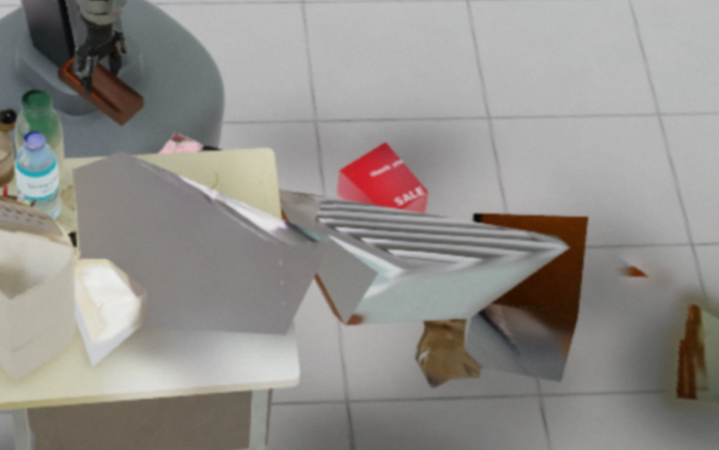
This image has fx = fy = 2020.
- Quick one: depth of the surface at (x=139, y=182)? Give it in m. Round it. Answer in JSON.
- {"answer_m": 3.4}
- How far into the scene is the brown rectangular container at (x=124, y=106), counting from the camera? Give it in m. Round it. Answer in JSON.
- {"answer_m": 3.6}
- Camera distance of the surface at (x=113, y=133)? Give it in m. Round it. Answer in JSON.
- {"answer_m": 4.4}
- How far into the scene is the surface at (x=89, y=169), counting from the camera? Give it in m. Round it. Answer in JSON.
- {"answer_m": 3.4}
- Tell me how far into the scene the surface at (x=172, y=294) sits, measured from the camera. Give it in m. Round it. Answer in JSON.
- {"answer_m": 3.5}
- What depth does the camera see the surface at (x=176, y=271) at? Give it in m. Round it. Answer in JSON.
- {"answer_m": 3.5}
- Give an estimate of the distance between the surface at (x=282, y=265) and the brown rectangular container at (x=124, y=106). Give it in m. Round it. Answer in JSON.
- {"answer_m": 0.4}
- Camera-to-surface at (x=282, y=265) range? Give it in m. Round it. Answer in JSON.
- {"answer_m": 3.5}
